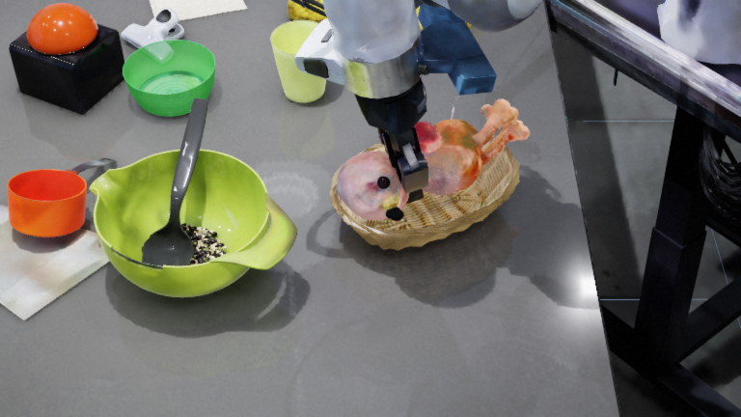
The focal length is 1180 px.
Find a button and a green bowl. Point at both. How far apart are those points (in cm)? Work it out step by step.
Button: at (45, 68), depth: about 149.8 cm
Green bowl: at (156, 76), depth: about 157.6 cm
Difference in the image plane: about 12.7 cm
Depth difference = 157.6 - 149.8 = 7.8 cm
Straight-line distance = sqrt(difference in the image plane^2 + depth difference^2) = sqrt(12.7^2 + 7.8^2) = 14.9 cm
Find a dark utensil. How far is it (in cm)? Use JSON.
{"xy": [165, 243], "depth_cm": 131.9}
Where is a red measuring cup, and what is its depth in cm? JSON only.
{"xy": [56, 210], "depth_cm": 131.4}
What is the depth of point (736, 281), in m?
2.405
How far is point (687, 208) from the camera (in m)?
1.944
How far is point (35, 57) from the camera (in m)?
1.497
